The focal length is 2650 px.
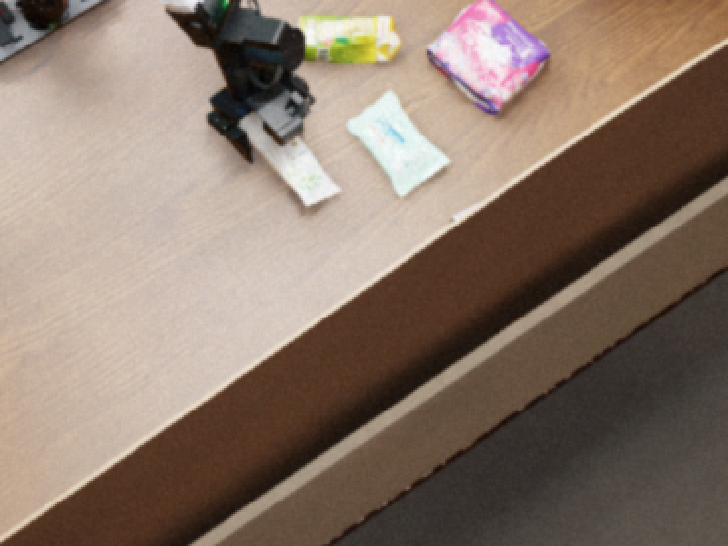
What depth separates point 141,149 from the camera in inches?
140.60

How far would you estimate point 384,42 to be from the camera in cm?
361.0

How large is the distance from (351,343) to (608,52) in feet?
3.263

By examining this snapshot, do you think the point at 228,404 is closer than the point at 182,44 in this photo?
Yes

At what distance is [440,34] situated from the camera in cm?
365.7

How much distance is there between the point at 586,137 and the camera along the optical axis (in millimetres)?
2749

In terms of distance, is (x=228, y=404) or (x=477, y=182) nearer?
(x=228, y=404)

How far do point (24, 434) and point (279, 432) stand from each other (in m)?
0.599

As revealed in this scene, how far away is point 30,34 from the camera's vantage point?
3579 mm

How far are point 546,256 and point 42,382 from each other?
74.8cm

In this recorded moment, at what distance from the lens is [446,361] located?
3.196m

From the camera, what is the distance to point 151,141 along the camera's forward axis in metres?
3.576

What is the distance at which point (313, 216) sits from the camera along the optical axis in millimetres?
3552

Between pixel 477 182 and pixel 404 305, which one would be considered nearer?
pixel 404 305

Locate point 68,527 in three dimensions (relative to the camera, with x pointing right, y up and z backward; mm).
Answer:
(-298, -256, -2676)

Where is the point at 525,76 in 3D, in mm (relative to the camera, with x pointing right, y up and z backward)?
(219, 267, -3590)

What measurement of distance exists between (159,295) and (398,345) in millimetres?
620

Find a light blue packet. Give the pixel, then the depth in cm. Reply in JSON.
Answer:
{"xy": [390, 137], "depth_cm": 356.9}

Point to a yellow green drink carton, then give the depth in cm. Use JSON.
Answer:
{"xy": [366, 32], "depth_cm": 360.8}
